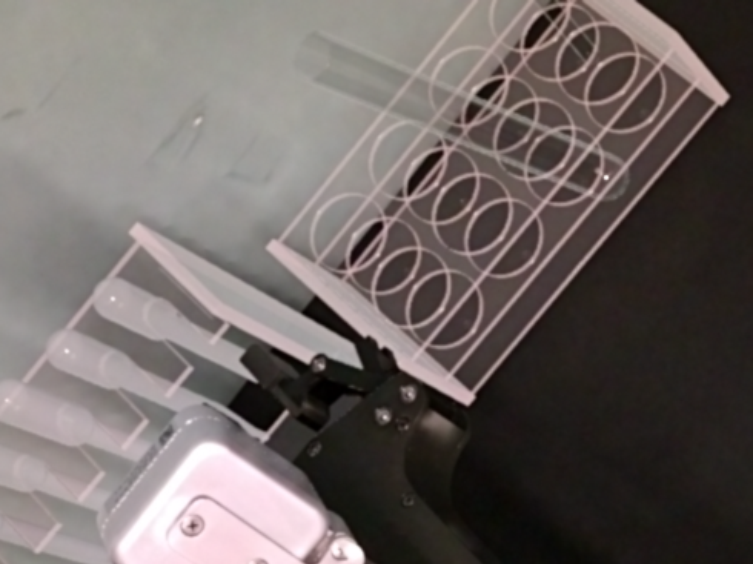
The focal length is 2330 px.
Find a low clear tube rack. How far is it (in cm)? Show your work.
Pixel: (440, 268)
Endpoints: (360, 333), (639, 3)
Apparent size = sqrt((639 - 360)^2 + (333 - 3)^2) = 432 px
Actual size: about 15.6 cm
Distance from the camera = focal length * actual size / apparent size = 2330 * 15.6 / 432 = 84.1 cm
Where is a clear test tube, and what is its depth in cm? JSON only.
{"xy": [515, 139], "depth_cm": 84.4}
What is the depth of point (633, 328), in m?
0.899
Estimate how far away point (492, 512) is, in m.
0.913
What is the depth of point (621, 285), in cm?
90.4
